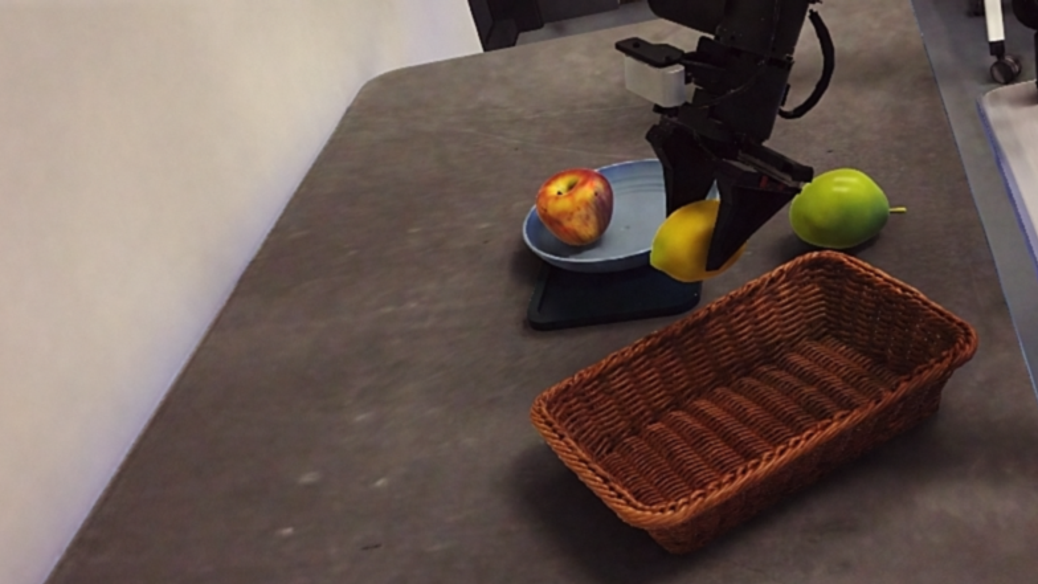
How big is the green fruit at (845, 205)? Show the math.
Actual span ≈ 7.9 cm
Endpoints: (802, 238), (874, 184)
Span in the image = sqrt((874 - 802)^2 + (238 - 184)^2) = 90 px
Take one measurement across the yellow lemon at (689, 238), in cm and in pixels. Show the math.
Actual span ≈ 5.6 cm
Endpoints: (672, 213), (715, 275)
Span in the image = sqrt((715 - 672)^2 + (275 - 213)^2) = 75 px
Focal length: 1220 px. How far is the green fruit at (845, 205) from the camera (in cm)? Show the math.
Depth = focal length * actual span / span in the image = 1220 * 7.9 / 90 = 107.1 cm
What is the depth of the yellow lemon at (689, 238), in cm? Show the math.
Depth = focal length * actual span / span in the image = 1220 * 5.6 / 75 = 91.1 cm
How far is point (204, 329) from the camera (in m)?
1.278
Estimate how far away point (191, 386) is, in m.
1.184
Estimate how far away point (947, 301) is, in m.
1.013
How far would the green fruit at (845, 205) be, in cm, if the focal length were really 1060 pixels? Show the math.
Depth = focal length * actual span / span in the image = 1060 * 7.9 / 90 = 93.0 cm
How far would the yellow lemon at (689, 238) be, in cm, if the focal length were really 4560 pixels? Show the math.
Depth = focal length * actual span / span in the image = 4560 * 5.6 / 75 = 340.5 cm
